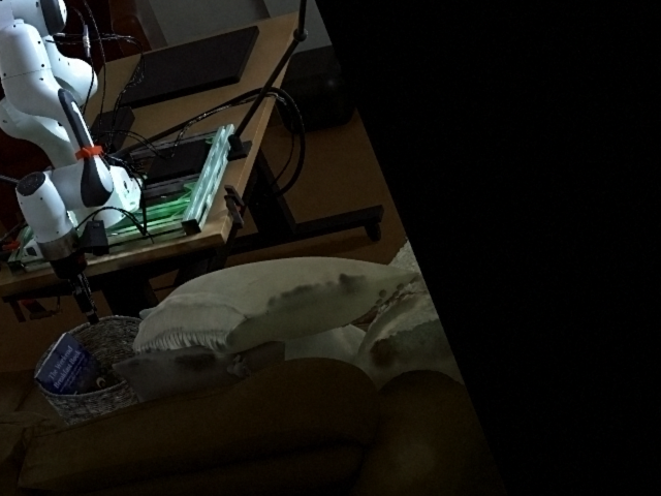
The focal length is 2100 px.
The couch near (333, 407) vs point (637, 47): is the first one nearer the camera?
no
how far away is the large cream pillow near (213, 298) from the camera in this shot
4.15 m
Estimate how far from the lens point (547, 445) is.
3.45 m
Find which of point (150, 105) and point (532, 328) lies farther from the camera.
point (150, 105)
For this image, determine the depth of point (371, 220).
6.09 m
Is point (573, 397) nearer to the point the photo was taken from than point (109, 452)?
yes
